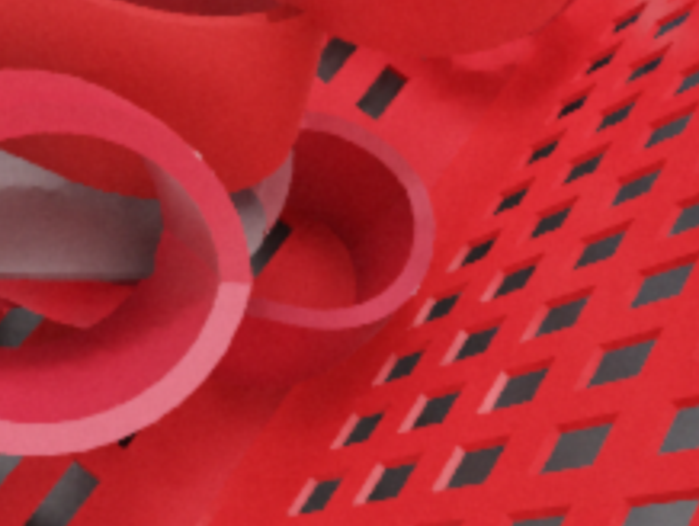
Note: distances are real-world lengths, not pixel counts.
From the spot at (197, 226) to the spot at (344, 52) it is 0.102 m.
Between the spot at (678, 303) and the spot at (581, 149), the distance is 0.058 m.
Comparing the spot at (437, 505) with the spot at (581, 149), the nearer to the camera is the spot at (437, 505).
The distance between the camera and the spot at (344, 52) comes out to 0.221 m.
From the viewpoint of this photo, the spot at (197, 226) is 0.125 m away.
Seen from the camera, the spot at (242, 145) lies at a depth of 0.142 m.
